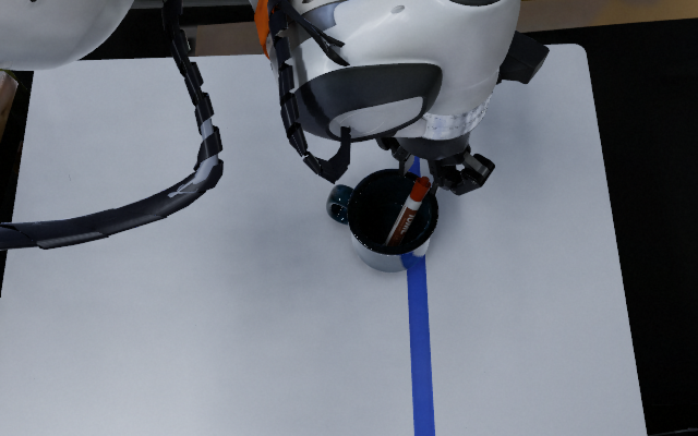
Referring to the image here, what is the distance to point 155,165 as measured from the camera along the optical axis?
36.56 inches

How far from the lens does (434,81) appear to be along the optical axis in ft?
1.600

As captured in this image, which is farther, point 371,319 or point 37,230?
point 371,319

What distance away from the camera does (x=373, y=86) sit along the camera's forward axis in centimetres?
47.2

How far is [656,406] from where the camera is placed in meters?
1.516

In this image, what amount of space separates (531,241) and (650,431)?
85.0 cm

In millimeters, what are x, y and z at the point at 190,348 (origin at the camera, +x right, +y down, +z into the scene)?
(-189, 155, 845)

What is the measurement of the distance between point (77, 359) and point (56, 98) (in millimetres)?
360

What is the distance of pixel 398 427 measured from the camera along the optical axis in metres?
0.809

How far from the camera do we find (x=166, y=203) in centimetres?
43.1

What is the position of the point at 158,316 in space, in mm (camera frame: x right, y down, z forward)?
(-230, 119, 859)

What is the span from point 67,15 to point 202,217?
589 mm

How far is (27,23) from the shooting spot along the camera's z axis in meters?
0.315

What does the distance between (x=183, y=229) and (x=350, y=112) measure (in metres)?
0.471

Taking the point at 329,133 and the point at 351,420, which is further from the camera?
the point at 351,420

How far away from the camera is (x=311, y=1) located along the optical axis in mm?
483

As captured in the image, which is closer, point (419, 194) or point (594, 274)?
point (419, 194)
